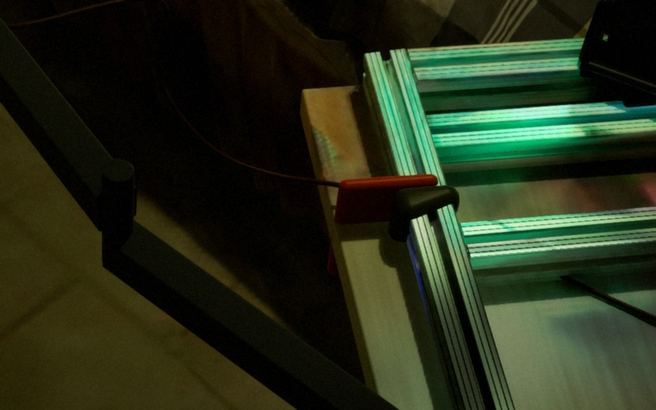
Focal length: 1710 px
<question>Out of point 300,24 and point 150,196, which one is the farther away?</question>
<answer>point 150,196</answer>
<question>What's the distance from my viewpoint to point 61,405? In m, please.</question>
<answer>2.08</answer>
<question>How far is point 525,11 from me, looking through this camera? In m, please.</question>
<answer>1.73</answer>
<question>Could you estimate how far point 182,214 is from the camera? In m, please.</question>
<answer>2.29</answer>
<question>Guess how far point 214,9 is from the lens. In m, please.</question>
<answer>2.06</answer>
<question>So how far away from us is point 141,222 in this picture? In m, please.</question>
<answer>2.27</answer>
